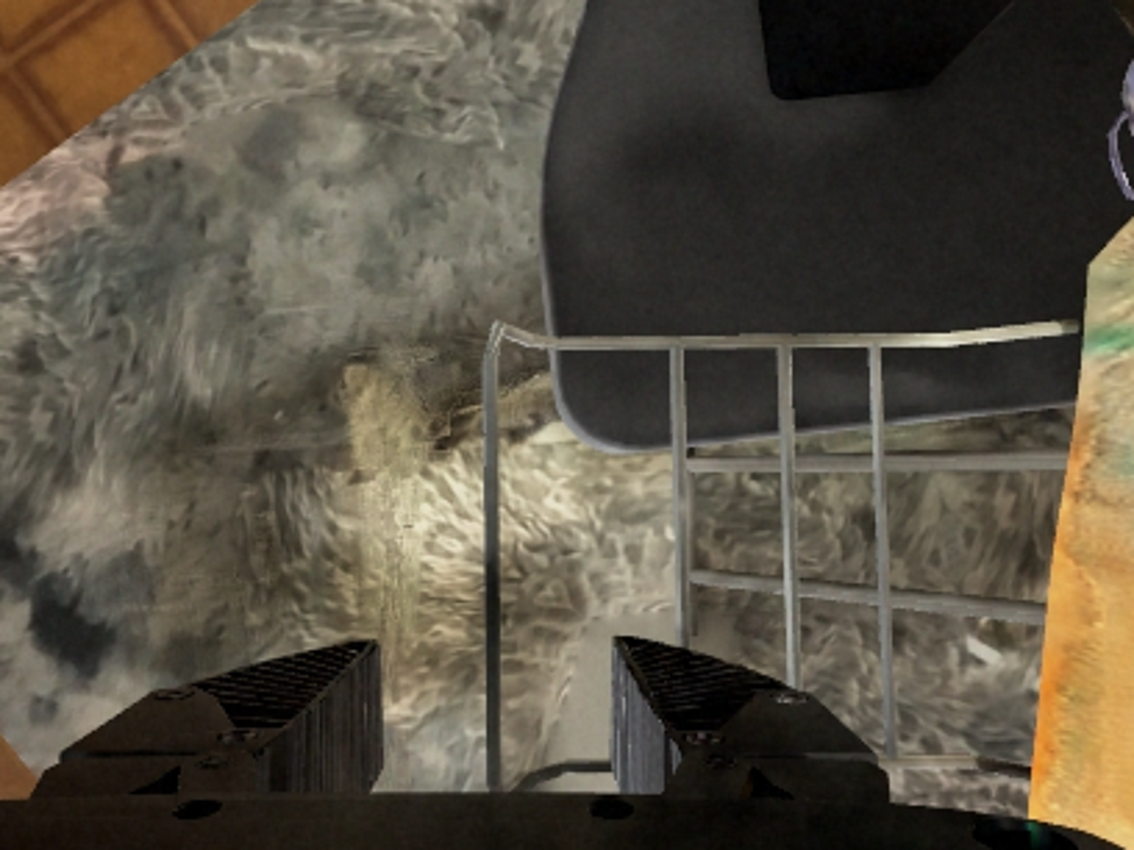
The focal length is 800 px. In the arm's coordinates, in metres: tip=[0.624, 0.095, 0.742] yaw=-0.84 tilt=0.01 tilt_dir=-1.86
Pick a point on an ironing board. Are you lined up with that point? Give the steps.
Ironing board: at (1096, 762)
Going straight down, the gripper lands at: (524, 509)
Gap right in the image: about 0.149 m
Gap up in the image: about -0.024 m
Image right, in the arm's axes = (cos(yaw), sin(yaw)) = (cos(-0.84), sin(-0.84)) = (0.667, -0.745)
Image up, in the arm's axes = (-sin(yaw), cos(yaw)) = (0.745, 0.667)
Move = gap right * image right + gap up * image up = 0.149 * (0.667, -0.745) + (-0.024) * (0.745, 0.667) = (0.082, -0.127) m
New position = tip + move = (0.624, 0.095) + (0.082, -0.127) = (0.706, -0.032) m
Length of the move = sqrt(0.082^2 + (-0.127)^2) = 0.151 m
Lined up (within 0.02 m)? 0.151 >= 0.02, so no
